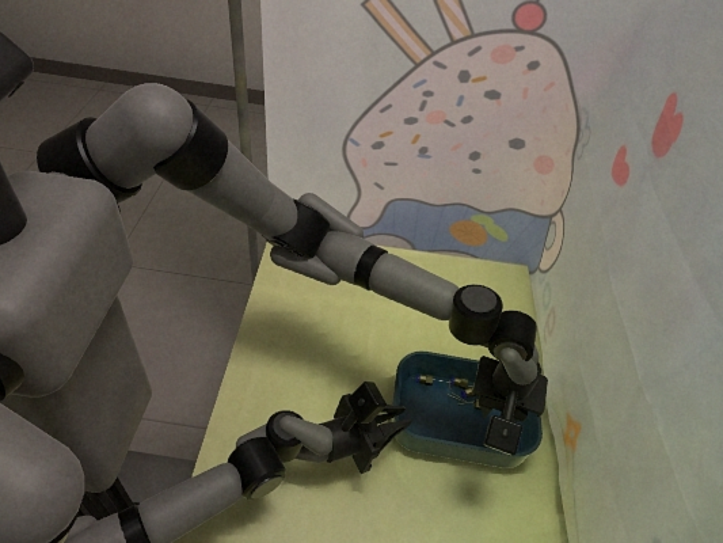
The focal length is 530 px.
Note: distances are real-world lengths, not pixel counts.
<question>How long would a straight line from point (177, 375) to point (598, 270) be?</question>
<answer>roughly 1413 mm</answer>
<question>what is distance between point (125, 500) and point (497, 227)</question>
<answer>roughly 974 mm</answer>
<question>Can you tell how far point (177, 375) is from the camera?</question>
<answer>roughly 1761 mm</answer>
<question>Next, the distance between point (23, 330) and point (383, 268).</question>
<answer>roughly 432 mm</answer>
<question>I'd like to know which is nearer the camera: point (598, 270) or point (497, 227).</question>
<answer>point (598, 270)</answer>
